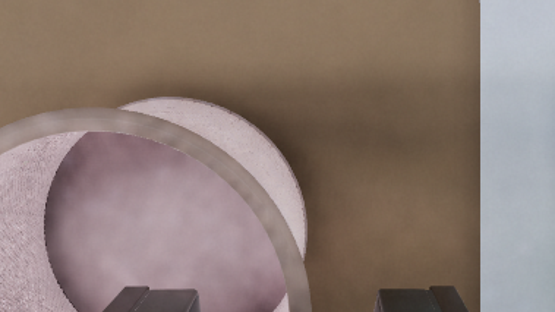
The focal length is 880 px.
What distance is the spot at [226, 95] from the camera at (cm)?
~28 centimetres
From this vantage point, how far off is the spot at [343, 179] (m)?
~0.28 metres
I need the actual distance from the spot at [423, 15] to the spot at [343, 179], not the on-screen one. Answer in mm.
~56 millimetres
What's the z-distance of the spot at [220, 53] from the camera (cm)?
~27 centimetres
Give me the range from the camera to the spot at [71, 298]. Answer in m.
~0.28 metres
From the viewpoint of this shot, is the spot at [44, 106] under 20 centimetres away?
No
